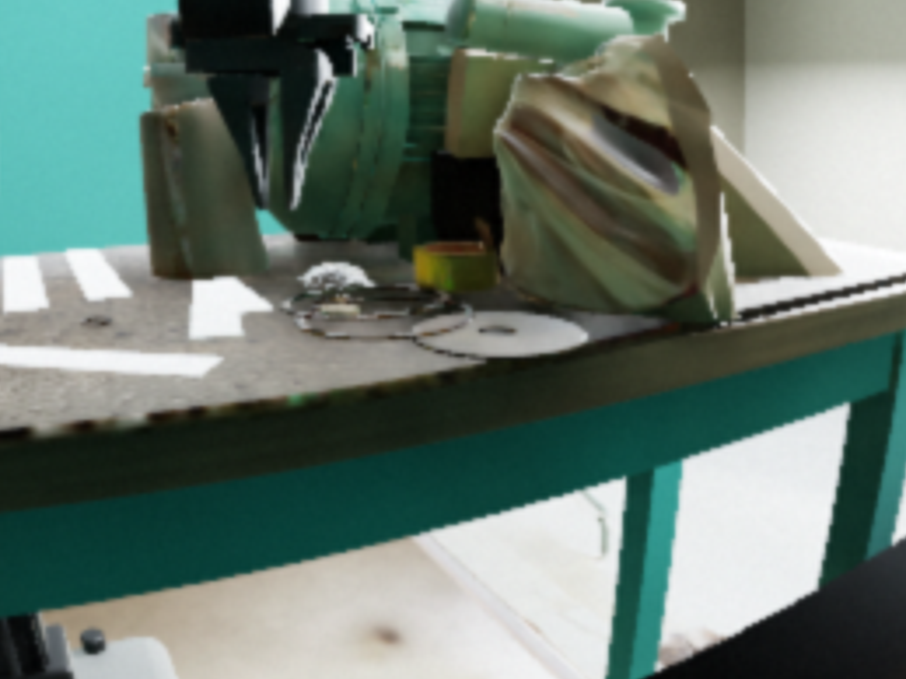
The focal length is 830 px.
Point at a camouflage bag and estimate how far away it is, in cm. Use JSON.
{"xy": [634, 236], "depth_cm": 45.2}
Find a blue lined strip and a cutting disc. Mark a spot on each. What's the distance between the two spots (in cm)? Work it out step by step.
Blue lined strip: pixel (75, 355), depth ≈ 36.1 cm
Cutting disc: pixel (459, 341), depth ≈ 38.7 cm
Gap in the image plane ≈ 18.0 cm
Depth gap = 38.7 − 36.1 = 2.6 cm
Straight-line distance = √(gap in the image plane² + depth gap²) = √(18.0² + 2.6²) = 18.2 cm
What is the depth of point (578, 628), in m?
1.582
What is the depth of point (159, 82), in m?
0.530
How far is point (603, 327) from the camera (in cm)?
42.1
